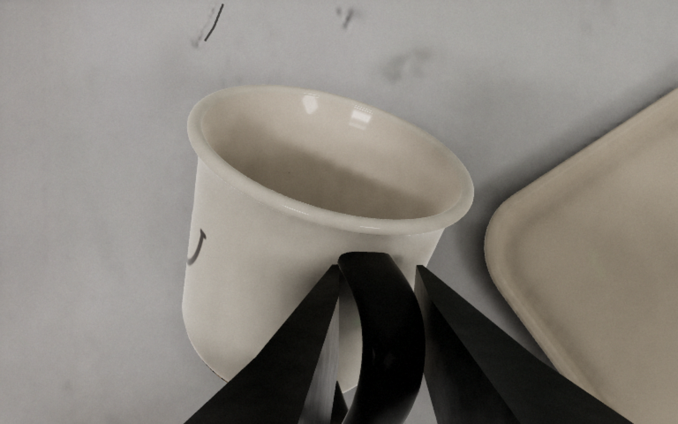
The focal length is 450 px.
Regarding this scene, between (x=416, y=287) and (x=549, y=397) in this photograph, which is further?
(x=416, y=287)

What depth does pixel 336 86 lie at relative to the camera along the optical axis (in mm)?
218

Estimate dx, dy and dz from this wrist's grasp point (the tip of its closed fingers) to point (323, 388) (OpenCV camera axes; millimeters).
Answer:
(-11, 12, -30)

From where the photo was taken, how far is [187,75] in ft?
0.723

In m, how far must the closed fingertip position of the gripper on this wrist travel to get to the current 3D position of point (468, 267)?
0.096

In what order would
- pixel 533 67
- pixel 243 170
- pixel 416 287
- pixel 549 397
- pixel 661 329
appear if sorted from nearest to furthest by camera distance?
1. pixel 549 397
2. pixel 416 287
3. pixel 243 170
4. pixel 661 329
5. pixel 533 67

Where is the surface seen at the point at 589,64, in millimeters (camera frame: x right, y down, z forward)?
(121, -71, 219)

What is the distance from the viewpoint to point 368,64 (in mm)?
221

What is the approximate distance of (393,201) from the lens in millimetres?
161

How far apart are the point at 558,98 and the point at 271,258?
174mm

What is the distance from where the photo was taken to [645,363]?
0.582ft

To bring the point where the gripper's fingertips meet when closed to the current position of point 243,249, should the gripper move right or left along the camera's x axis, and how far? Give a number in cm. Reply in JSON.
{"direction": "left", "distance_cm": 3.2}

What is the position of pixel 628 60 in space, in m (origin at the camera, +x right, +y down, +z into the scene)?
(0.140, -0.073, 0.219)

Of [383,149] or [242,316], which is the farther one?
[383,149]

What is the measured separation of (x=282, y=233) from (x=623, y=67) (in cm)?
20.4

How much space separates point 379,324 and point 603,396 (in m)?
0.137

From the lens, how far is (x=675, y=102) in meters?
0.201

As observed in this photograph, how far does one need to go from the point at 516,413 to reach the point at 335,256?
53mm

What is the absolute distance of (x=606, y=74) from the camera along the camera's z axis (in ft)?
0.713

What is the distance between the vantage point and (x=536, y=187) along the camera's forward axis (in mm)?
189

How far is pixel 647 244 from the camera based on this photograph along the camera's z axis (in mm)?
191

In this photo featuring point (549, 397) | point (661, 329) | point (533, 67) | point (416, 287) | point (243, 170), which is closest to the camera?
point (549, 397)

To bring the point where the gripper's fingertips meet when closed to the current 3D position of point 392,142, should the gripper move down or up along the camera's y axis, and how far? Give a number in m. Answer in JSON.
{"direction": "up", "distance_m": 0.042}

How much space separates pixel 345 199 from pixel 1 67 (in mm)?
188

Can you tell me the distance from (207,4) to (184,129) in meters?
0.071

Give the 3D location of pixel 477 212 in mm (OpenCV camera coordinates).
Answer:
(61, 0, 199)

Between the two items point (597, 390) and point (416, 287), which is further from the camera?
point (597, 390)
